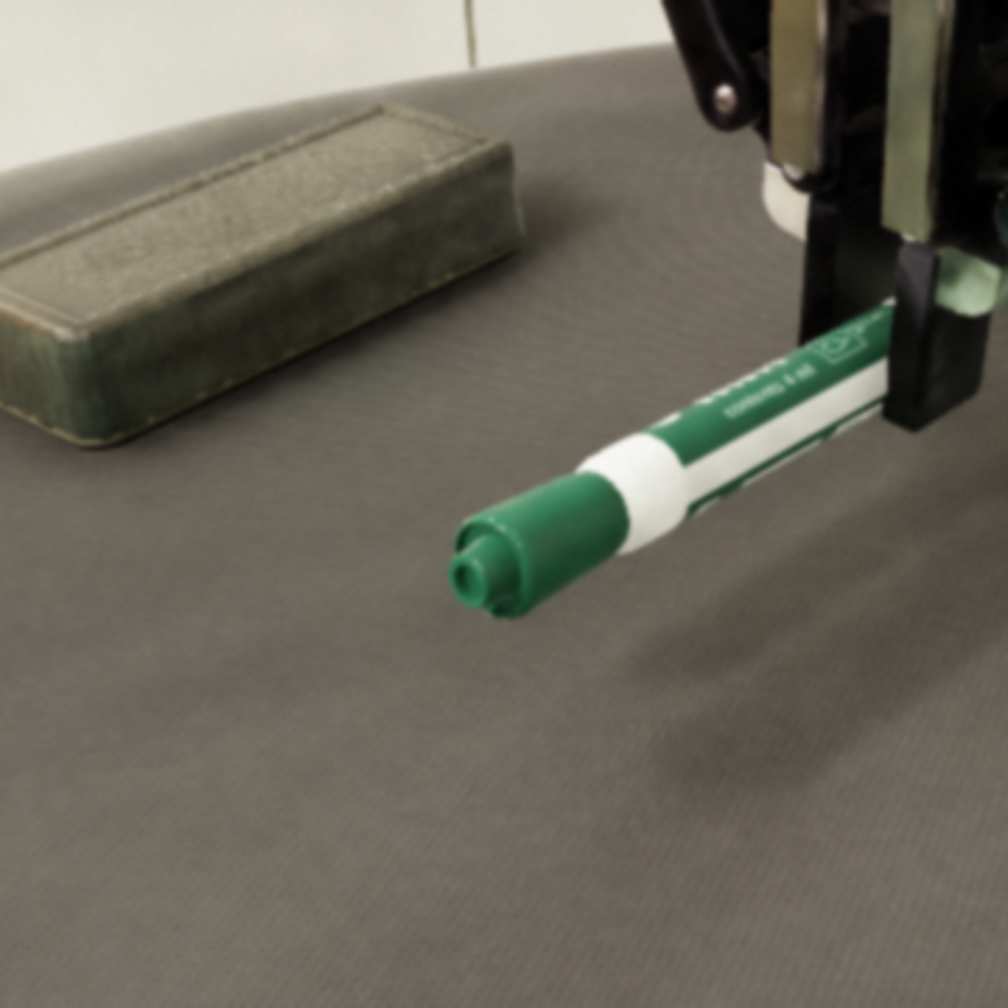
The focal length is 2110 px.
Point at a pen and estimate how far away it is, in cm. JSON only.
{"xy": [807, 396], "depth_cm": 36.3}
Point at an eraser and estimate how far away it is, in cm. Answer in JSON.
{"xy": [362, 180], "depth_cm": 48.3}
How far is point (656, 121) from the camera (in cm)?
56.9
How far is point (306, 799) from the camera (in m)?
0.335
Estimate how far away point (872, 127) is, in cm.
37.2
